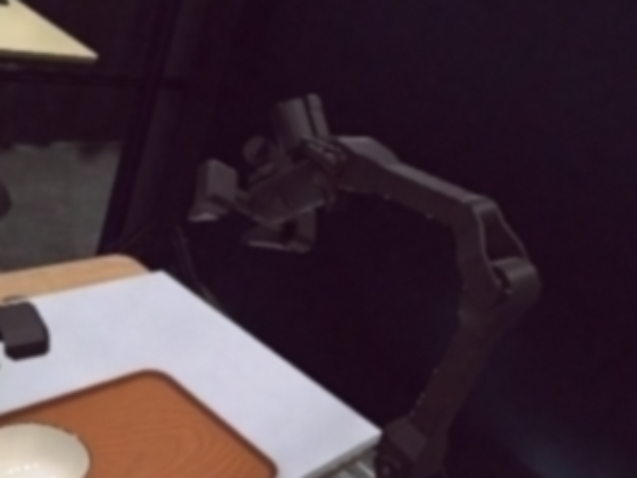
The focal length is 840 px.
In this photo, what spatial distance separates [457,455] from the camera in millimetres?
2205

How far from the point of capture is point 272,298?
8.490 ft

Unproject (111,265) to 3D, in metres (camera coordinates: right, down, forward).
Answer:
(-0.344, 0.046, 1.520)

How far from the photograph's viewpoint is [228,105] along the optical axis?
2.650 metres

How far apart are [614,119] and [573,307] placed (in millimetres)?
447

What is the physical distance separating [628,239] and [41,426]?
4.196ft

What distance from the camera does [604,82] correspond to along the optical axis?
1.754m

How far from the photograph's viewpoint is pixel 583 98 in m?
1.785

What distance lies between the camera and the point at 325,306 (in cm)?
243.9

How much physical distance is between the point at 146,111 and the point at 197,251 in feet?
2.528

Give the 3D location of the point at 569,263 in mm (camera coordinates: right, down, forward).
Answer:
(594, 57, 1900)

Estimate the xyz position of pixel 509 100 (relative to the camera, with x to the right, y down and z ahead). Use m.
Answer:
(0.461, -0.330, 1.955)

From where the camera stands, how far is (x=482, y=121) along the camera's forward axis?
201.5 cm

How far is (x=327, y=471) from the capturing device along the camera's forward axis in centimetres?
117.8

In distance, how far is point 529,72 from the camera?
6.252 ft
